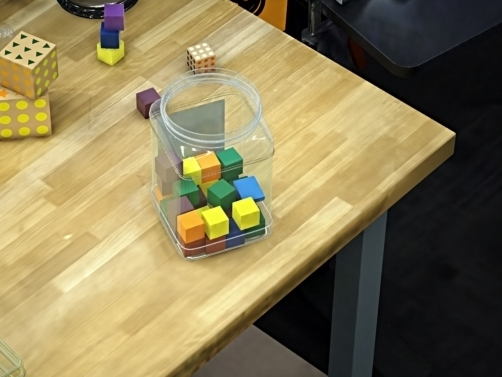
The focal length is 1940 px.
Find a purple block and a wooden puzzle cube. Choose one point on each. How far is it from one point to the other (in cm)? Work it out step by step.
Purple block: at (113, 19), depth ~ 255.0 cm
Wooden puzzle cube: at (25, 57), depth ~ 241.7 cm
Gap across the image ~ 11.6 cm
Depth gap = 255.0 - 241.7 = 13.3 cm
Straight-line distance = sqrt(gap across the image**2 + depth gap**2) = sqrt(11.6**2 + 13.3**2) = 17.6 cm
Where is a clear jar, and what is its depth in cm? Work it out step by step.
Pixel: (216, 115)
Edge pixels: (210, 67), (214, 254)
Span in pixels = sqrt((214 - 210)**2 + (254 - 67)**2) = 187 px
Real span ~ 22.5 cm
Depth = focal length * real span / span in pixels = 1940 * 22.5 / 187 = 233.4 cm
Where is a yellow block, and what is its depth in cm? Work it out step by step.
Pixel: (107, 57)
Edge pixels: (97, 53), (123, 52)
Span in pixels = sqrt((123 - 97)**2 + (53 - 52)**2) = 26 px
Real span ~ 3.5 cm
Depth = focal length * real span / span in pixels = 1940 * 3.5 / 26 = 261.2 cm
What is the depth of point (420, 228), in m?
3.41
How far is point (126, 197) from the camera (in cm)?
242.0
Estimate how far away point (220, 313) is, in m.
2.29
